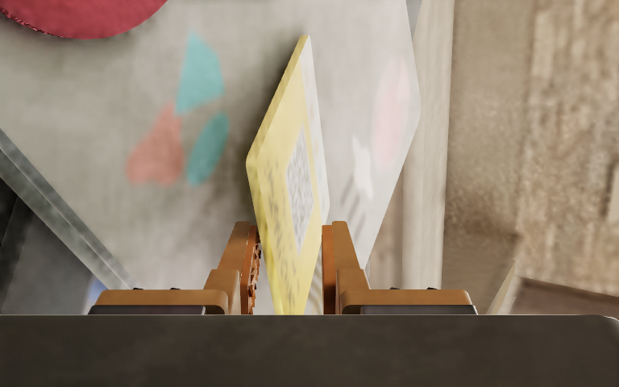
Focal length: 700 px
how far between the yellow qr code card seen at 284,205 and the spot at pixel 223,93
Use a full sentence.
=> The yellow qr code card seen at 284,205 and the spot at pixel 223,93 are 39 millimetres apart.
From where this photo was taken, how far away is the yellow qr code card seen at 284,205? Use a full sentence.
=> The depth of the yellow qr code card seen at 284,205 is 215 millimetres.
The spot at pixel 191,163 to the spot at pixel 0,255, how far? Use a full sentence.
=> The estimated distance from the spot at pixel 0,255 to the spot at pixel 191,163 is 56 millimetres.
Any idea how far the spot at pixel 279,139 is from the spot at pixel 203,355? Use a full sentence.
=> The distance of the spot at pixel 279,139 from the spot at pixel 203,355 is about 98 millimetres.
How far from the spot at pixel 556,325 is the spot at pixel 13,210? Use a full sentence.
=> The distance of the spot at pixel 13,210 from the spot at pixel 556,325 is about 133 millimetres.
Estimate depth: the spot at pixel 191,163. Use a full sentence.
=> The spot at pixel 191,163 lies at roughly 202 millimetres from the camera.
